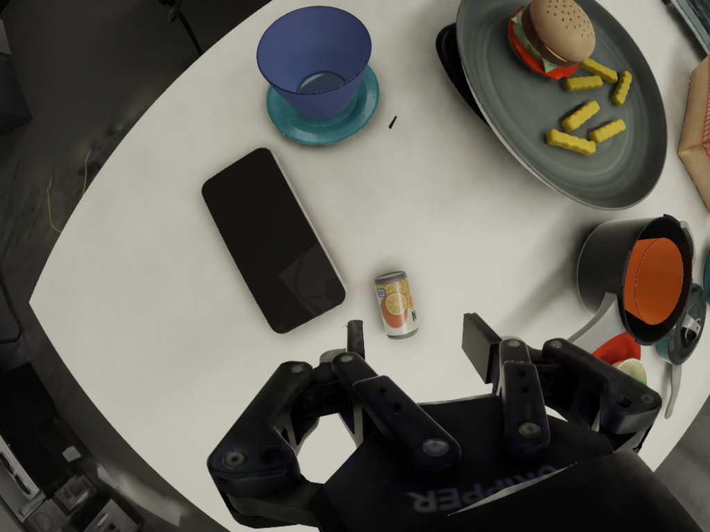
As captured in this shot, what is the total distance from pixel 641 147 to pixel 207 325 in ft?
1.551

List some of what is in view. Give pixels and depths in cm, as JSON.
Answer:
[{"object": "small toy can", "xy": [395, 284], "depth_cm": 24.2}, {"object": "blue cup", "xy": [304, 66], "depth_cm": 23.7}, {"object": "yellow stick", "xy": [570, 82], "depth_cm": 21.0}, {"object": "toy hamburger", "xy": [541, 40], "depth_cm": 17.8}, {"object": "black smartphone", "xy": [274, 228], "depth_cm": 25.1}]

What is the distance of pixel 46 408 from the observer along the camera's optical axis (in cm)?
98.5

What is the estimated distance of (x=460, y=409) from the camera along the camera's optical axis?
0.087 metres

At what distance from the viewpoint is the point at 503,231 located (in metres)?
0.268

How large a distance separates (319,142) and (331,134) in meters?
0.013

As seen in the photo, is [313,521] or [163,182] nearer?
[313,521]

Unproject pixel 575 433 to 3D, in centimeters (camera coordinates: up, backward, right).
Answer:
(-4.7, -6.6, 6.2)

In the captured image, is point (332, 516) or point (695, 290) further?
point (695, 290)

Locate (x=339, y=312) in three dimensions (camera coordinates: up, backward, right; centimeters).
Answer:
(-4.0, -27.2, -1.3)

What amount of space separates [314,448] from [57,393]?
1.755 metres

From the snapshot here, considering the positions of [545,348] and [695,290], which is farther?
[695,290]

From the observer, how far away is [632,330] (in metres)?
0.224

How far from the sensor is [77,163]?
0.966 metres

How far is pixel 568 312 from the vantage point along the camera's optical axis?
275 millimetres

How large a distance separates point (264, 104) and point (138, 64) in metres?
1.289

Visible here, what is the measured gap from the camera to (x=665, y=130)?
19.4cm

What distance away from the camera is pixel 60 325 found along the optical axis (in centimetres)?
27.2
